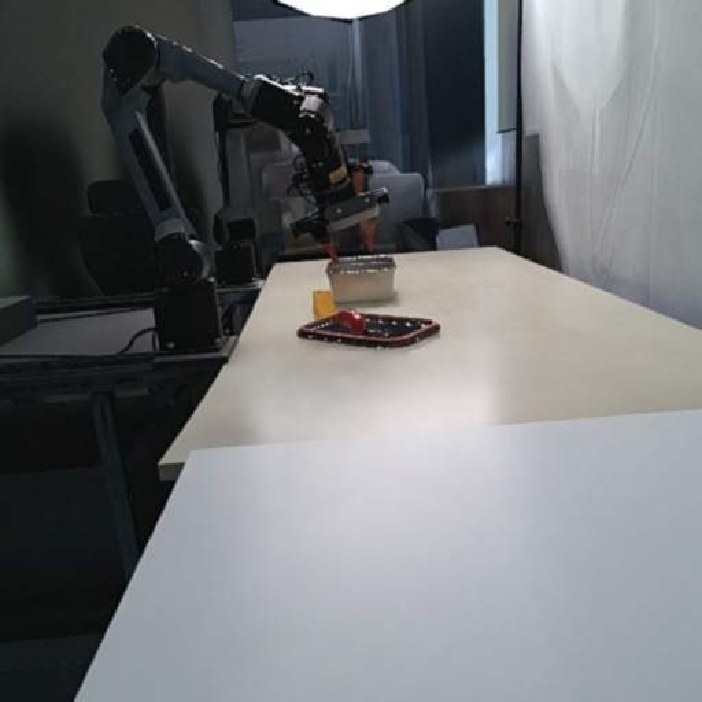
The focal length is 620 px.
### What's the additional depth of the steel lunch box seen at (362, 283) compared with pixel (225, 543)?
A: 119.9cm
B: 82.2cm
B

### What depth would a depth sensor at the camera report for pixel (464, 376)?
A: 78.7cm
B: 132.0cm
A

### Taking depth into account, what's the distance between the steel lunch box seen at (362, 283) and the dark clear lid seen at (391, 328)?
A: 25.9cm
B: 16.5cm
A

### As seen in the photo, which lies farther from the camera: pixel (678, 551) or pixel (71, 554)?
A: pixel (678, 551)
B: pixel (71, 554)
B

### From the camera, how far is the dark clear lid seen at (391, 328)?
A: 103.7cm
B: 190.9cm
C: 351.3cm
D: 646.4cm
A

### Please compare pixel (603, 682) and pixel (218, 498) and say which is nearer to the camera.
A: pixel (218, 498)
B: pixel (603, 682)
B

### Work out how far pixel (21, 701) is from pixel (225, 543).
A: 102.4cm
B: 52.9cm
C: 198.2cm
D: 27.4cm
A

